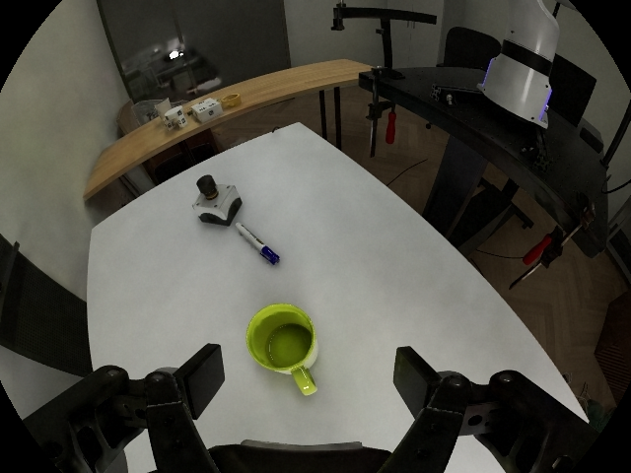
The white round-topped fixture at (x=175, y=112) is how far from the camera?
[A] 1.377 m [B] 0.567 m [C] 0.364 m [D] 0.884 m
[D] 0.884 m
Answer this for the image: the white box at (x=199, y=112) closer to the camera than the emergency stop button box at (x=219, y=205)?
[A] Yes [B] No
[B] No
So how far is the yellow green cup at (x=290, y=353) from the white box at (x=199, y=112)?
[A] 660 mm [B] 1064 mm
[B] 1064 mm
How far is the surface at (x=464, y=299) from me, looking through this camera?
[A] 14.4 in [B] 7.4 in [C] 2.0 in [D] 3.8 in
[A] 14.4 in
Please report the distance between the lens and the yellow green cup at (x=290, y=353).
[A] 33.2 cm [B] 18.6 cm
[A] 33.2 cm
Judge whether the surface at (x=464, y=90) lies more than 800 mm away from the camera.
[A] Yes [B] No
[B] No
